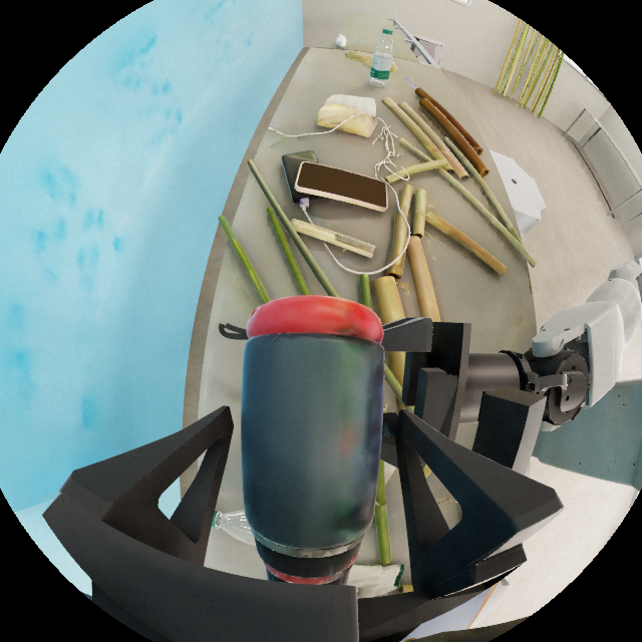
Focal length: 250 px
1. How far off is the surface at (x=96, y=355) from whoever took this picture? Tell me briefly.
About 541 mm from the camera.
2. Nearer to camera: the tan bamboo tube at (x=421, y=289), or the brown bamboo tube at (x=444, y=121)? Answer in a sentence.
That would be the tan bamboo tube.
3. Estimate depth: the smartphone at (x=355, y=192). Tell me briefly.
405 mm from the camera.
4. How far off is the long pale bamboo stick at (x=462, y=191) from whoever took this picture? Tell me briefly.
437 mm, roughly.
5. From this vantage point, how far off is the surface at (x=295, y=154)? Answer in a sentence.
The surface at (x=295, y=154) sits about 428 mm away.
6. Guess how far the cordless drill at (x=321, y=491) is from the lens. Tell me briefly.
Somewhere near 62 mm.
